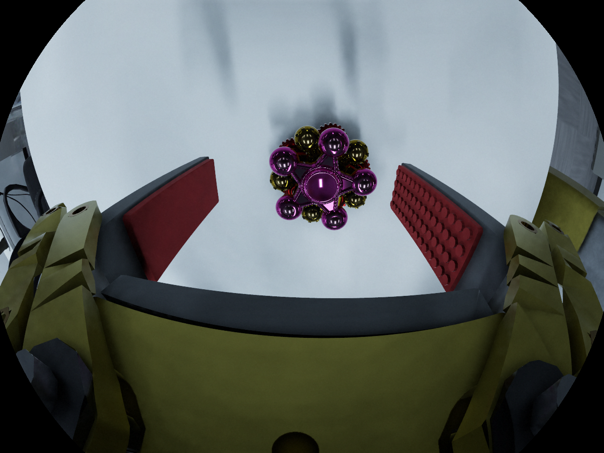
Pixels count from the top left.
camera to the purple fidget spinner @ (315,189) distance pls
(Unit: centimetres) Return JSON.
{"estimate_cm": 14.0}

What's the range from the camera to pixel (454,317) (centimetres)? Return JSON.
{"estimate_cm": 2.0}

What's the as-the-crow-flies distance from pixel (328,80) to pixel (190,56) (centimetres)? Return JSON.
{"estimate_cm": 11.3}

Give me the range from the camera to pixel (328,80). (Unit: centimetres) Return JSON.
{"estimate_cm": 13.3}

